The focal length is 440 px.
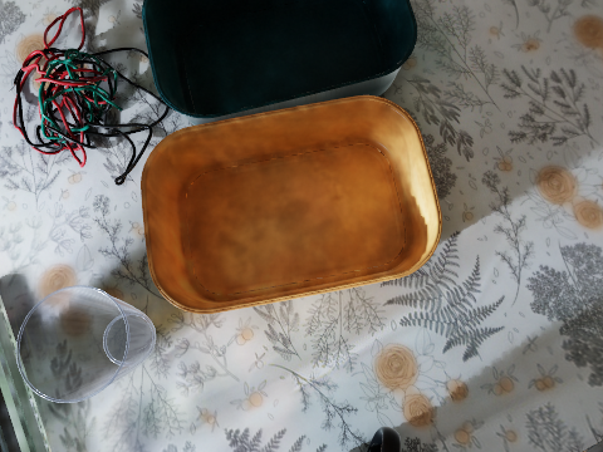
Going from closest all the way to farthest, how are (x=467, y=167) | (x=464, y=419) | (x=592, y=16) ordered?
(x=464, y=419)
(x=467, y=167)
(x=592, y=16)

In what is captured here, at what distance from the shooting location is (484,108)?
44.6 centimetres

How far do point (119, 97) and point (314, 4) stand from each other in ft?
0.753

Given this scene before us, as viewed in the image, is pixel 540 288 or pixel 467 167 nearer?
pixel 540 288

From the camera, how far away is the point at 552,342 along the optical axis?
392 millimetres

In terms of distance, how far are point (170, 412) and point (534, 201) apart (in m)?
0.395

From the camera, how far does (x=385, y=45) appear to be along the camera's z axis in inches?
18.15

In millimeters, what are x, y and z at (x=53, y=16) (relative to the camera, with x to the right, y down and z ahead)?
(-276, -233, 497)

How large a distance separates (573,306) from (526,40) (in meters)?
0.280

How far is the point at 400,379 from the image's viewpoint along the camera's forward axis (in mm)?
392

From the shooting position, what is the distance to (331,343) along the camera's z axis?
402 mm

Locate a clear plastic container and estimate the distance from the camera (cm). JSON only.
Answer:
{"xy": [83, 332], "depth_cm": 38.9}

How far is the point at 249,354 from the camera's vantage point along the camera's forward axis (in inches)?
15.90

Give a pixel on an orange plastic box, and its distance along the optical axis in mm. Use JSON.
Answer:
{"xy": [320, 206], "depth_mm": 428}

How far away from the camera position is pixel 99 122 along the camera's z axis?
456mm

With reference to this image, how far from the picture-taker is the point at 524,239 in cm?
41.4

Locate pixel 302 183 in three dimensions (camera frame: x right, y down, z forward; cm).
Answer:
(0.1, -4.2, 43.4)

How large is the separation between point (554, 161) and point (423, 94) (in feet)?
0.479

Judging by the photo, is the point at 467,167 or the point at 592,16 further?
the point at 592,16

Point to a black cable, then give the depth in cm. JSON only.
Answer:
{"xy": [16, 82], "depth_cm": 43.7}
